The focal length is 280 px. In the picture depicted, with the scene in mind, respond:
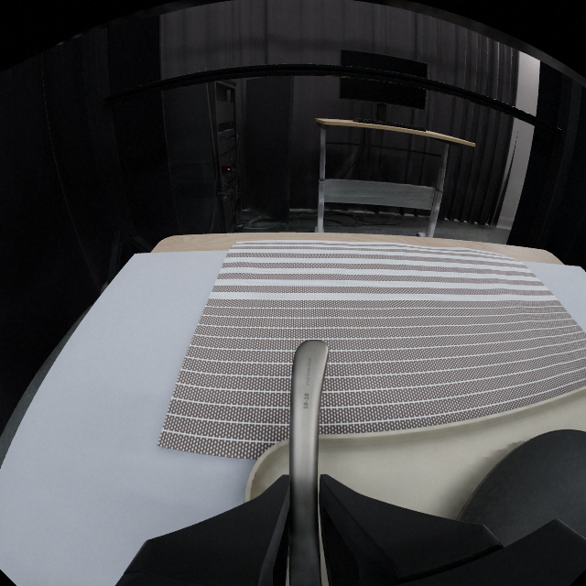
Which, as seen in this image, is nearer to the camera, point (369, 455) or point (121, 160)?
point (369, 455)

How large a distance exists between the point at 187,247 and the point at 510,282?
1.538 ft

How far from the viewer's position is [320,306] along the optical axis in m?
0.256

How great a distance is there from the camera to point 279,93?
53.18 inches

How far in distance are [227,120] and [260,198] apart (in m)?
0.601

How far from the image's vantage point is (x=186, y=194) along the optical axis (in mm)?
1404

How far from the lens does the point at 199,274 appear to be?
30.3 centimetres

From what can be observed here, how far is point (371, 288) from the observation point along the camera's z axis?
278 millimetres

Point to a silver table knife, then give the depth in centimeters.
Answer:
[301,520], 7.8 centimeters

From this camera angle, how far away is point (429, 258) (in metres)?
0.330

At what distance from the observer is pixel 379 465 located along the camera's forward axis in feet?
0.442

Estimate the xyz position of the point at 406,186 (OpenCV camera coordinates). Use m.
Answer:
(0.715, -0.669, 1.552)

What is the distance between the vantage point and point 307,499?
85 millimetres

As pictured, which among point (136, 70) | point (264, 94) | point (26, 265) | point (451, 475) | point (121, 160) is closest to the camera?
point (451, 475)

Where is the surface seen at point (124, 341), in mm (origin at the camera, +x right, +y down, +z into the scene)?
(-154, 44, 218)

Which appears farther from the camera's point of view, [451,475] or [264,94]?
[264,94]

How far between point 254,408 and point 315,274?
16.8 centimetres

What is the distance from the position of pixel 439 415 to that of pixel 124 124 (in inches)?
63.80
